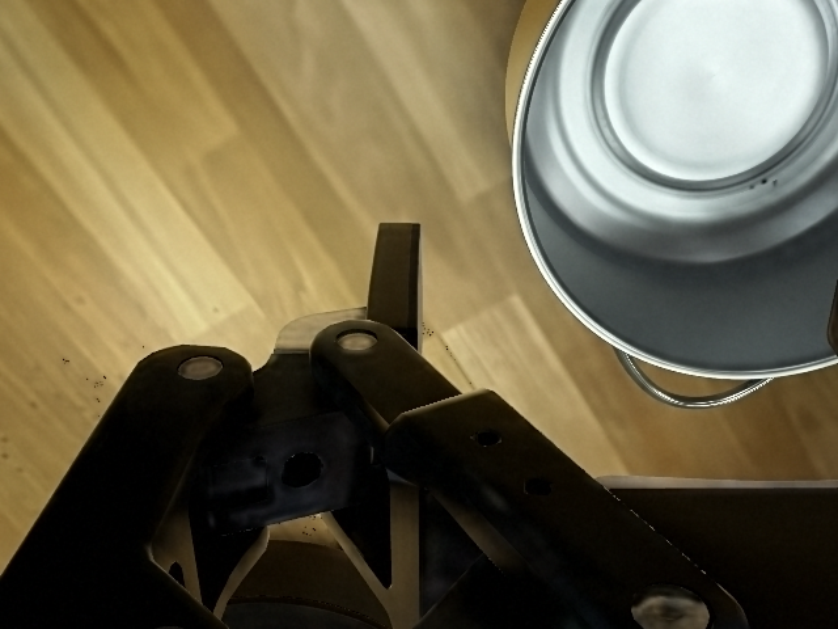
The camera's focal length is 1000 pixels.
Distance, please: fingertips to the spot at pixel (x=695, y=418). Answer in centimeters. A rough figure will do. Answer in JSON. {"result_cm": 16}
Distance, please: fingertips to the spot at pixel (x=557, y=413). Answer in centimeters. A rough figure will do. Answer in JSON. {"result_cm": 15}
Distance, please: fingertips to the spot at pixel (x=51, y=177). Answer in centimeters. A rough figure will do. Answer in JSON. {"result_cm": 17}
